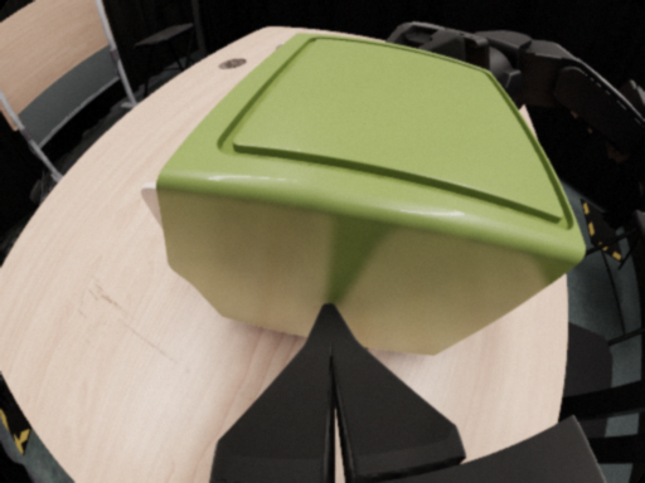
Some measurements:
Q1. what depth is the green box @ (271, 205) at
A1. 62 millimetres.

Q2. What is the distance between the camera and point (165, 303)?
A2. 174 millimetres.

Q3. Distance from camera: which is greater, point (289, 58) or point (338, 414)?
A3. Point (289, 58).

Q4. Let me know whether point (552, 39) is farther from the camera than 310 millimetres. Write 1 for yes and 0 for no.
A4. 1

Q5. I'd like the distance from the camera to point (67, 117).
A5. 985 millimetres.

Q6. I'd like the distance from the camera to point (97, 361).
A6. 144 millimetres.

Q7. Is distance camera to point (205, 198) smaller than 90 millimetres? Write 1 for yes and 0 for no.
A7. 1

